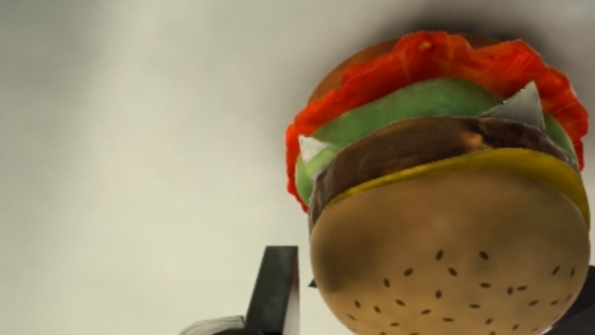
Estimate the distance between the camera and the toy hamburger near (475, 254). Answer in a sentence.

The distance between the lens and the toy hamburger near (475, 254) is 5.6 inches.

What's the camera-distance offset of the spot at (154, 279) beyond the spot at (347, 236)? Answer in a sentence.

Relative to the camera, the spot at (154, 279) is deeper than the spot at (347, 236) by 5.0 inches.

what's the real distance the spot at (439, 301) to the toy hamburger near (475, 254)
Answer in a sentence.

Going straight from the spot at (439, 301) to the toy hamburger near (475, 254) covers 0.5 inches.

depth check: the spot at (404, 106) beyond the spot at (42, 85)? True or false?

false

